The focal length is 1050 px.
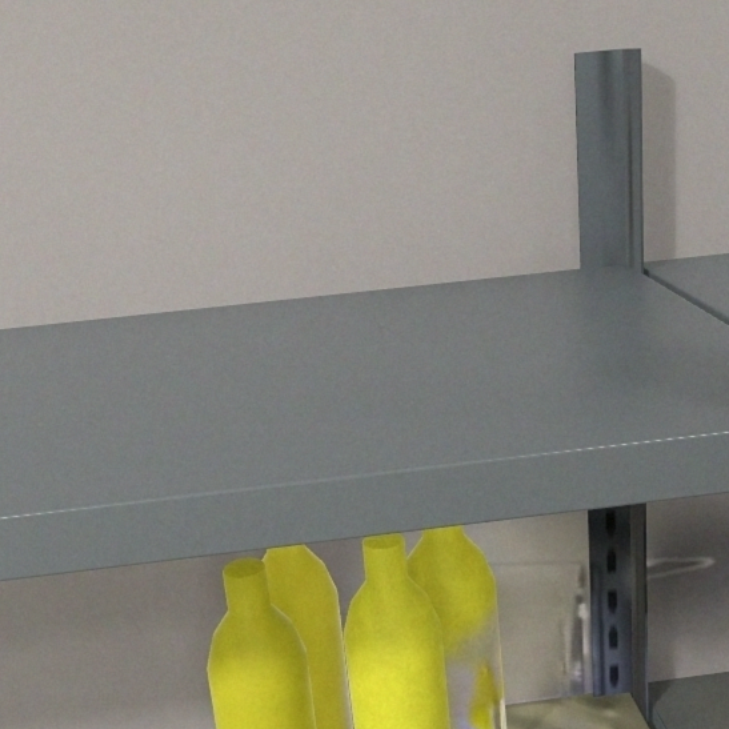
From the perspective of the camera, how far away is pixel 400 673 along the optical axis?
2.449 feet

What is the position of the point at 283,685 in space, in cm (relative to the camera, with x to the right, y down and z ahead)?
(-5.7, 22.4, 72.8)

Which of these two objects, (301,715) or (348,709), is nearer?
(301,715)

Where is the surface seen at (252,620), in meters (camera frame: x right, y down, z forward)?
(-0.078, 0.178, 0.730)

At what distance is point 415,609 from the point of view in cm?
75.0

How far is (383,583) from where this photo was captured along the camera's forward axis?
74.9cm

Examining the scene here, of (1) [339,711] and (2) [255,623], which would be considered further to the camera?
(1) [339,711]

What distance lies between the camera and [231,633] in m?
0.73

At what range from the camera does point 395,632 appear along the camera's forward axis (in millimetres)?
743

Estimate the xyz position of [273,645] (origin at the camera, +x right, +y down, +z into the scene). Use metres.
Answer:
(-0.063, 0.196, 0.727)

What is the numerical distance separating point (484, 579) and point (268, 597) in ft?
0.59

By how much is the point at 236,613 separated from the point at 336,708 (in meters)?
0.16

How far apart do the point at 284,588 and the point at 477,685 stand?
6.85 inches

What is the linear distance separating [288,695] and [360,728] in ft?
0.26

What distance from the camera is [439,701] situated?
30.30 inches

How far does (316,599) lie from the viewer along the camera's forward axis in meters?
0.81

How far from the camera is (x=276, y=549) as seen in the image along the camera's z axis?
81.1 centimetres

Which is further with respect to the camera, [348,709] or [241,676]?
[348,709]

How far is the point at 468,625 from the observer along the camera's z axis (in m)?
0.81

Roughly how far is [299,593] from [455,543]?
0.13 meters
